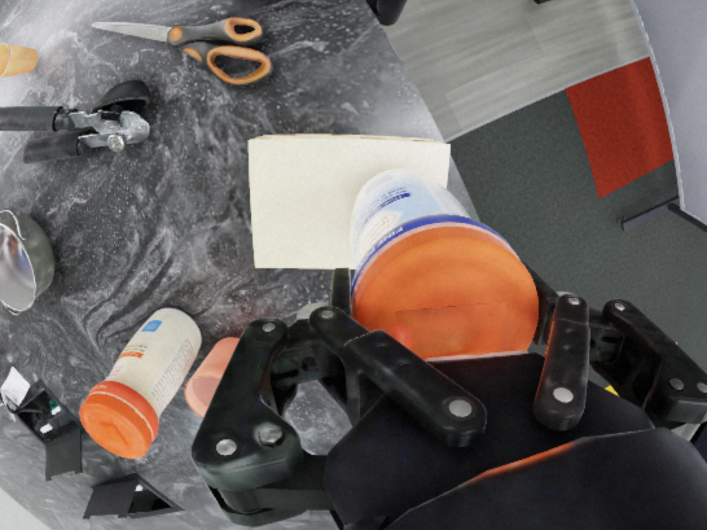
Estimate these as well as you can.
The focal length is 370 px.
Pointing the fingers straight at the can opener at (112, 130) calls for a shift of ten inches to the left and three inches up.
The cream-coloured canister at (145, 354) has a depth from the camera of twelve inches.
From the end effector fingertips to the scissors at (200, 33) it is twelve inches.
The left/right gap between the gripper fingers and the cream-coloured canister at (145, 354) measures ten inches to the left.
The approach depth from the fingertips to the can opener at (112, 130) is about six inches.
